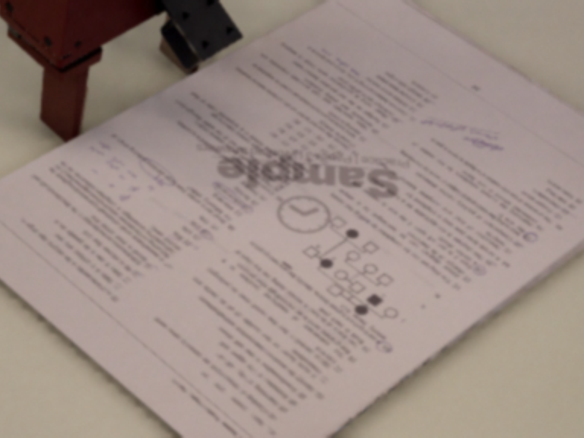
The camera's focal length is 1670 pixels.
Quick check: how far is pixel column 376, row 303 from pixel column 143, row 175 (cm)? Answer: 13.3
How far into the scene is pixel column 557, row 306, counting from the camera (cm)? Answer: 76.7
What is the distance between pixel column 557, row 306 and pixel column 391, row 171, measured point to point (cm)? Answer: 10.8
How far is pixel column 391, row 171 from where the picture was taken (cm)? Answer: 81.5
Tell me the distance from the viewpoint to pixel column 391, row 193. Measure in cm. Answer: 80.3
